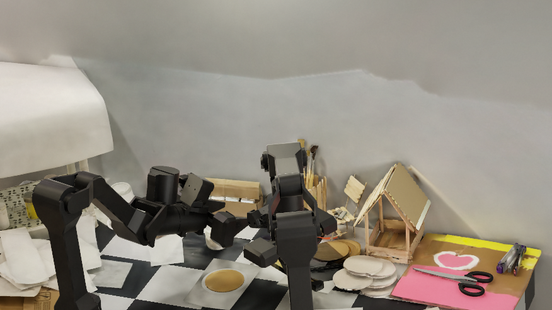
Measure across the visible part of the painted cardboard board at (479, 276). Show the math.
Physical size ~ 24.1 cm
Edge pixels: (410, 263), (527, 285)
Apparent size = sqrt((527 - 410)**2 + (285 - 263)**2) = 119 px
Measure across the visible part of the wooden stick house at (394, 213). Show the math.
Physical size ~ 13.4 cm
Edge pixels: (365, 202), (424, 225)
Apparent size = sqrt((424 - 365)**2 + (225 - 202)**2) = 63 px
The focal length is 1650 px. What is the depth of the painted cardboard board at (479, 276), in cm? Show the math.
Depth = focal length * physical size / apparent size = 1650 * 24.1 / 119 = 334.2 cm
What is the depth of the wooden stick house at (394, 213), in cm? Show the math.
Depth = focal length * physical size / apparent size = 1650 * 13.4 / 63 = 351.0 cm
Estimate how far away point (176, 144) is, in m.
3.52
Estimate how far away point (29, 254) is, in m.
3.35
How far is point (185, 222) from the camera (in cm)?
316.2
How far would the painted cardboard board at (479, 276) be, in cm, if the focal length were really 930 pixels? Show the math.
Depth = focal length * physical size / apparent size = 930 * 24.1 / 119 = 188.3 cm
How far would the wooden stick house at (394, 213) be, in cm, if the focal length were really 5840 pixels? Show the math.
Depth = focal length * physical size / apparent size = 5840 * 13.4 / 63 = 1242.2 cm
